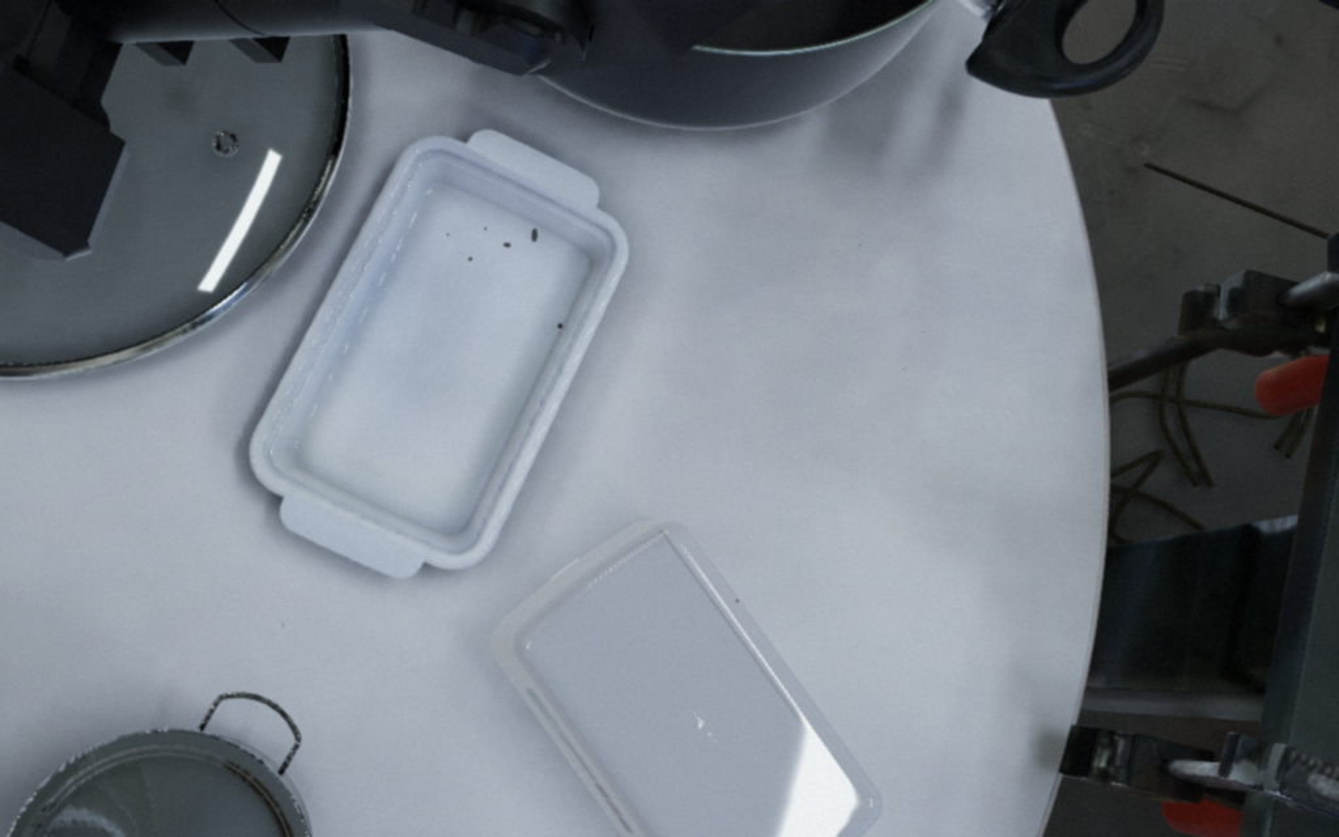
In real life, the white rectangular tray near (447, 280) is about 17.9 centimeters long.
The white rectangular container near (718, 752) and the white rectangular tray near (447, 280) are 21.9 centimeters apart.
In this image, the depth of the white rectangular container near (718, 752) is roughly 48.3 centimeters.
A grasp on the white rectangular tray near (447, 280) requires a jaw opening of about 10.0 centimeters.
